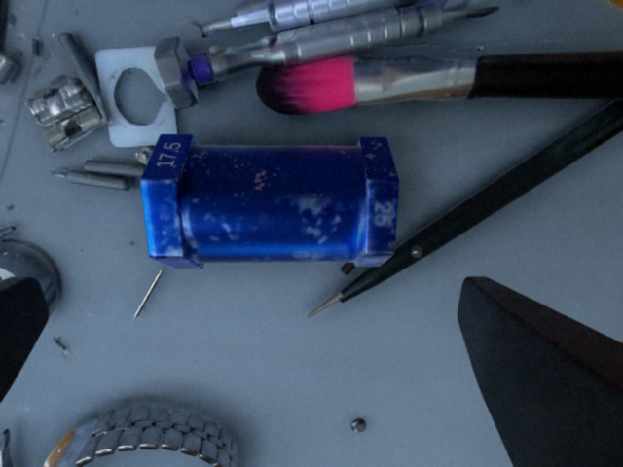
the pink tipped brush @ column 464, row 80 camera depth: 125 mm.
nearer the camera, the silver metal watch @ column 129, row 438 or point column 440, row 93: Point column 440, row 93.
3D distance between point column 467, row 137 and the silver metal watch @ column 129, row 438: 169 mm.
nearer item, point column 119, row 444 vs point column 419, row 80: Point column 419, row 80.
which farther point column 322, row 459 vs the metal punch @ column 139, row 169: Point column 322, row 459.
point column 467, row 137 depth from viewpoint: 143 mm.
